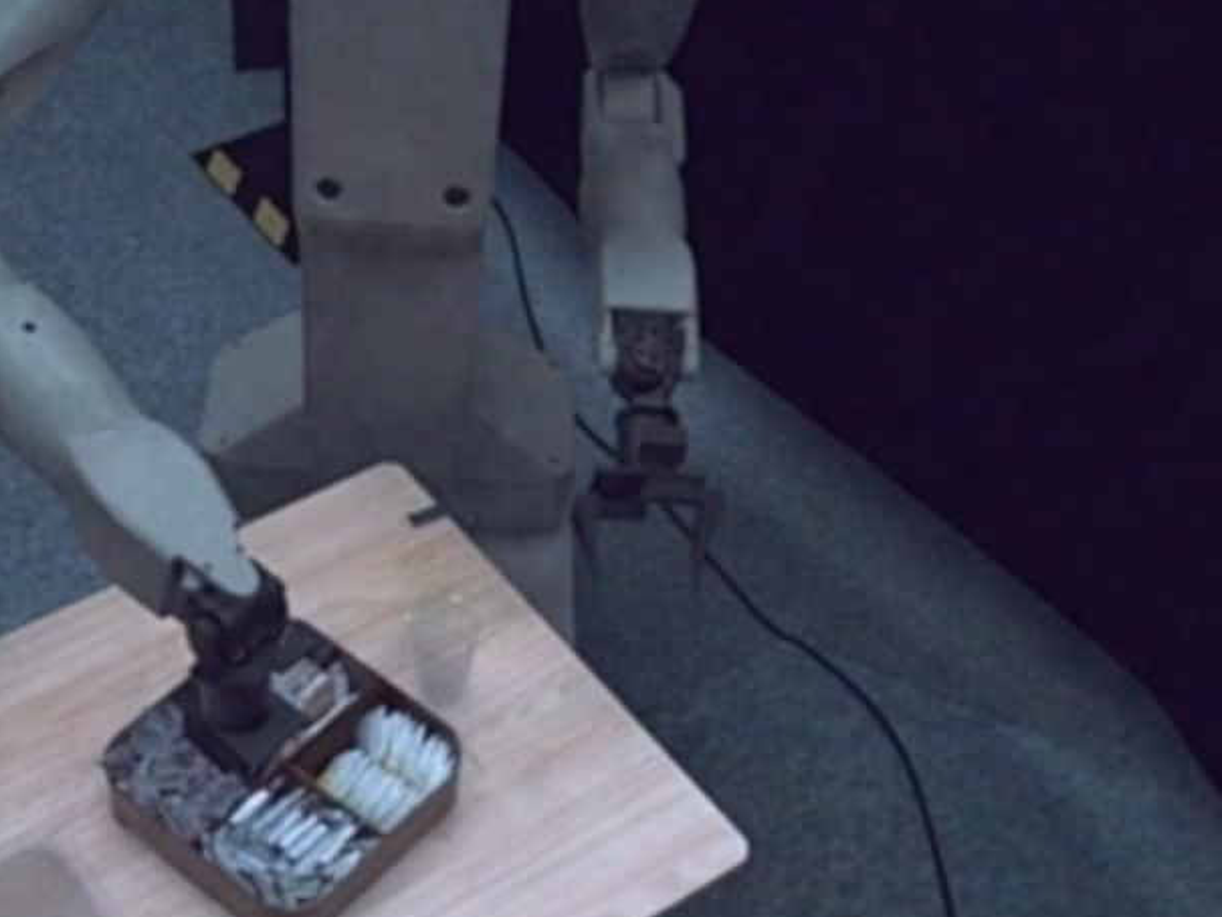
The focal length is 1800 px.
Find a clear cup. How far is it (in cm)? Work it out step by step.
Location: (443, 623)
Edges: (444, 598), (444, 704)
Size in the image = 704 - 598 = 106 px
True size ~ 10.4 cm
Depth = focal length * true size / size in the image = 1800 * 10.4 / 106 = 176.6 cm
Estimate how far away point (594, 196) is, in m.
1.821
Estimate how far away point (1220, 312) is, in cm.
221.0
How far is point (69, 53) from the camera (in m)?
1.518
